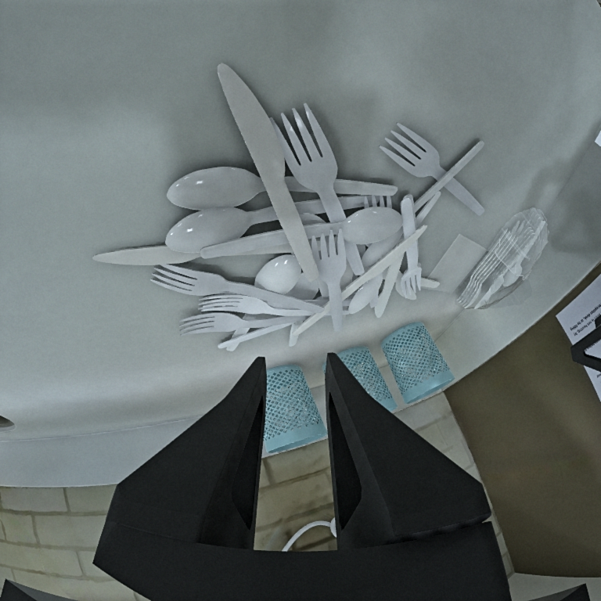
The photo places the white plastic fork near (248, 306) at a depth of 0.253 m.
The camera's distance to the blue cup near (307, 435) comes out to 0.356 m.
In camera coordinates, the surface at (166, 314) has a depth of 0.237 m.
From the lens, the surface at (219, 416) is about 0.068 m away.
